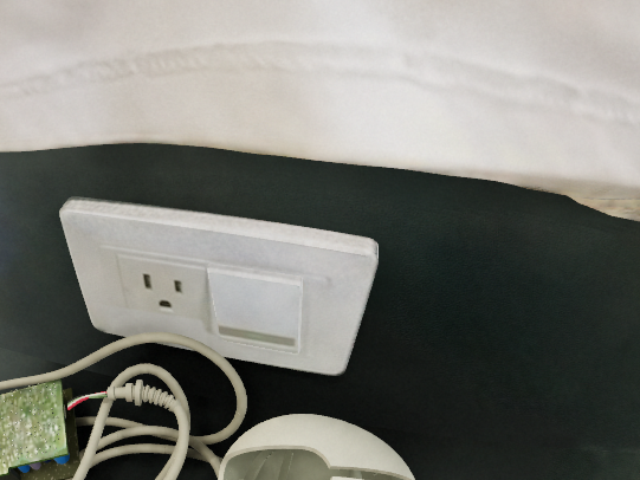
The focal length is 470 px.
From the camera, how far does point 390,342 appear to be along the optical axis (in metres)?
0.197

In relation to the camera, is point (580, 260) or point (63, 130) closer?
point (63, 130)

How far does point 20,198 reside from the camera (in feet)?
0.564

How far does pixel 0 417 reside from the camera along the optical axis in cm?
18.5

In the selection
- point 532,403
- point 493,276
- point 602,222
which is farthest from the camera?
point 532,403

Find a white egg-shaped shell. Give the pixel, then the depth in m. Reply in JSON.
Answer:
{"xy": [340, 474], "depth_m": 0.207}

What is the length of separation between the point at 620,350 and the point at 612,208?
0.080m

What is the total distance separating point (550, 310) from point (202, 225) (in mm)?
138

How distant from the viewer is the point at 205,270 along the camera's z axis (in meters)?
0.172

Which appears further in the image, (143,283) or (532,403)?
(532,403)

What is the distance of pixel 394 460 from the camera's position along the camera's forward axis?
17.7 centimetres

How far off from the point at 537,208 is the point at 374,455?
0.359 feet

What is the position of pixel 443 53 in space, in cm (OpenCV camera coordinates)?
(2.6, -3.8, 9.1)

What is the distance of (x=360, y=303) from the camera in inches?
6.78

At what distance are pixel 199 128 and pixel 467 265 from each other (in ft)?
0.357

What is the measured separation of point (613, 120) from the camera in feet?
0.312

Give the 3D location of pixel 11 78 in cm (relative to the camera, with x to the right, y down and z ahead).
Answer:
(-8.0, -4.6, 10.3)

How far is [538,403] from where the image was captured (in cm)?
21.2
